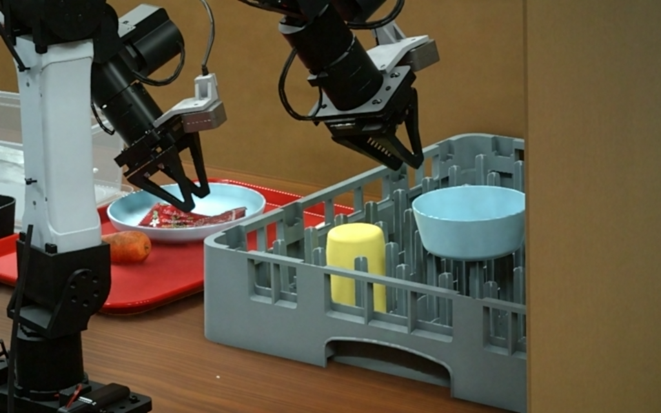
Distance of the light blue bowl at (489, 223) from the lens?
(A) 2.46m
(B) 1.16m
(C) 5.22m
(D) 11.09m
(A)
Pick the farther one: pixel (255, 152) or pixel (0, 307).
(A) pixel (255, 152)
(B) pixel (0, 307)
(A)
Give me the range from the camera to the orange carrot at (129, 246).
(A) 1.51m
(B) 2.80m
(B)
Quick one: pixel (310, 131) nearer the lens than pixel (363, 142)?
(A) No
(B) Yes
(A)
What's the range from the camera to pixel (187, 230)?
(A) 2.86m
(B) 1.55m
(A)
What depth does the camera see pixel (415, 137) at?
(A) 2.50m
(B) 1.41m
(A)
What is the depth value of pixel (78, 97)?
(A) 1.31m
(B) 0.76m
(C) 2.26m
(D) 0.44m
(C)
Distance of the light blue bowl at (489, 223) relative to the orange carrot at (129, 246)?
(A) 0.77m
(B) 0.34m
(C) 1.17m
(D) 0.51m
(D)
